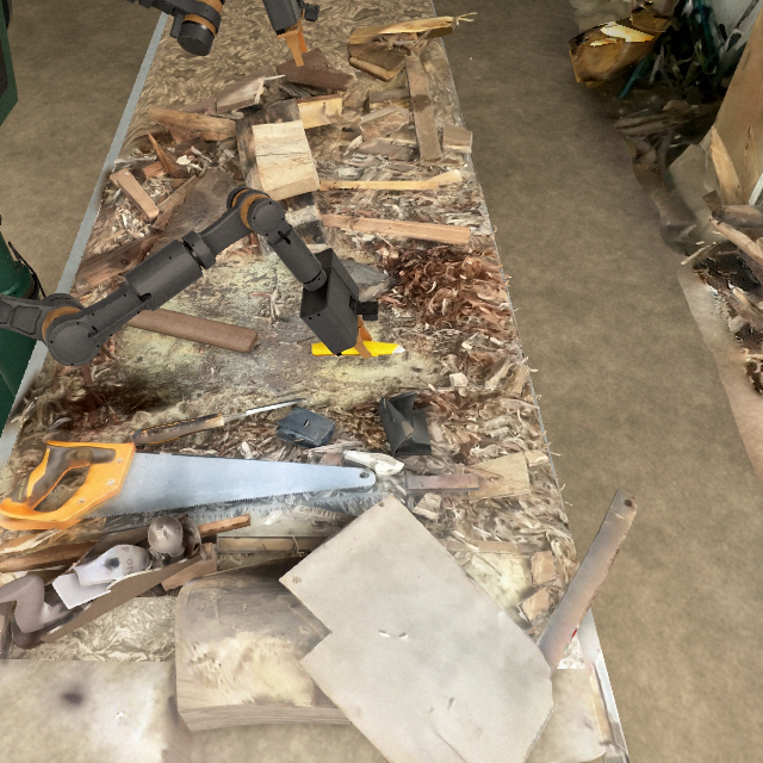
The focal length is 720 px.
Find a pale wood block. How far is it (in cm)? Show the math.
Pixel: (297, 171)
Edge pixels: (257, 164), (310, 151)
Span in pixels = √((310 − 257)² + (164 − 151)²) = 55 px
Real span ≈ 10.5 cm
Depth = focal length × real span ÷ span in pixels = 720 × 10.5 ÷ 55 = 137.5 cm
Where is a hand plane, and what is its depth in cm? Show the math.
Pixel: (88, 585)
Edge pixels: (88, 549), (116, 607)
Span in pixels = √((116 − 88)² + (607 − 549)²) = 64 px
Real span ≈ 7.8 cm
Depth = focal length × real span ÷ span in pixels = 720 × 7.8 ÷ 64 = 87.8 cm
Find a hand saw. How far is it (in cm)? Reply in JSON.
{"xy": [118, 482], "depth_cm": 100.5}
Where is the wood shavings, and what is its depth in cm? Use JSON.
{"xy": [485, 436], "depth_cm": 108.9}
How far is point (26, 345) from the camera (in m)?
1.411
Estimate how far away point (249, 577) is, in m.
0.881
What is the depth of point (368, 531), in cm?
92.1
